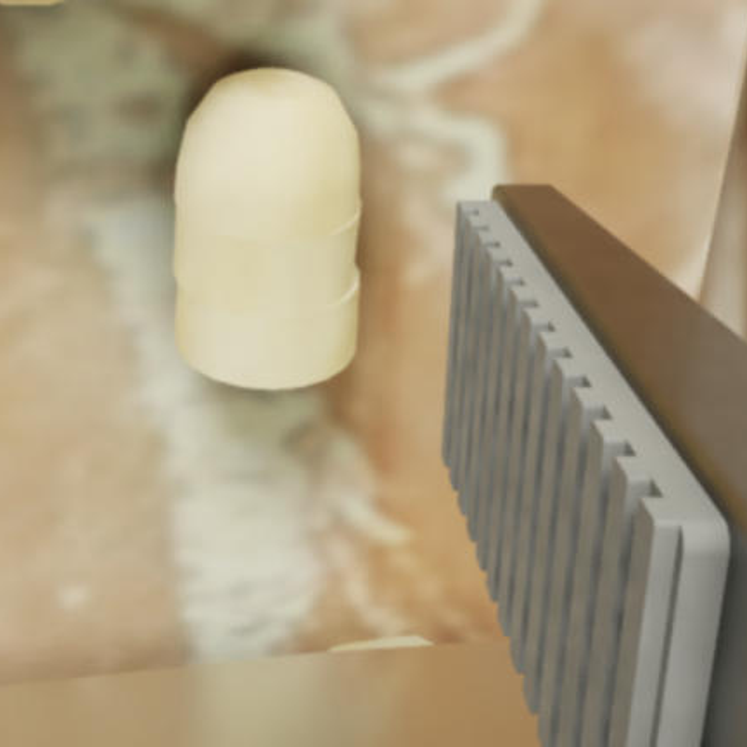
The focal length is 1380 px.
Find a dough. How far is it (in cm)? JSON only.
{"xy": [286, 351], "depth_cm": 18.4}
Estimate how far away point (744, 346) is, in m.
0.07
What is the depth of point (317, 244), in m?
0.18
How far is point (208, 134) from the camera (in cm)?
17.4
